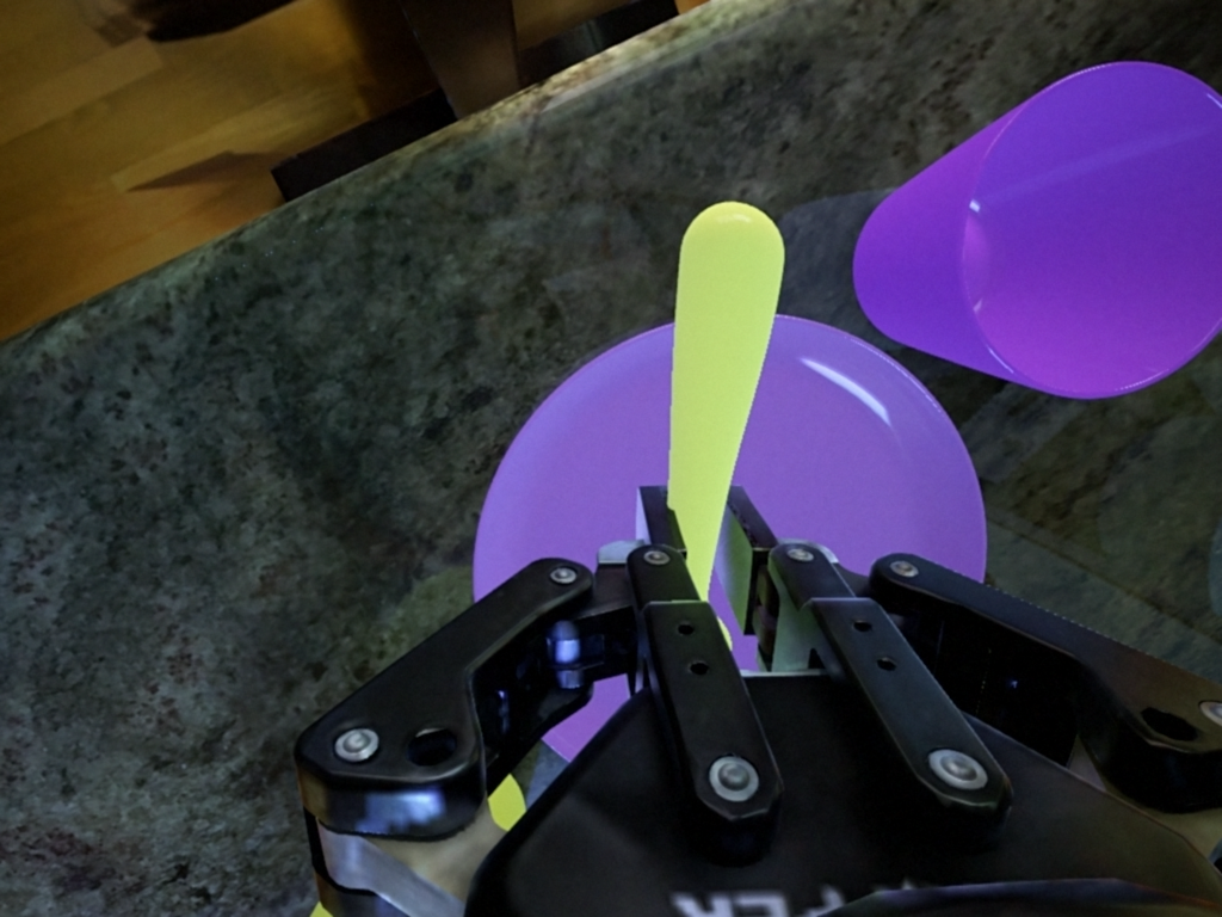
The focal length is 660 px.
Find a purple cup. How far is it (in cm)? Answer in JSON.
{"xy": [1103, 182], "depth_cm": 18.9}
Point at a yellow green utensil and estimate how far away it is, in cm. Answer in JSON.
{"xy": [730, 343], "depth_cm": 13.8}
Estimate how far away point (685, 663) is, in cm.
9.1
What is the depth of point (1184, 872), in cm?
7.0
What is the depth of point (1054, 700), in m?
0.110
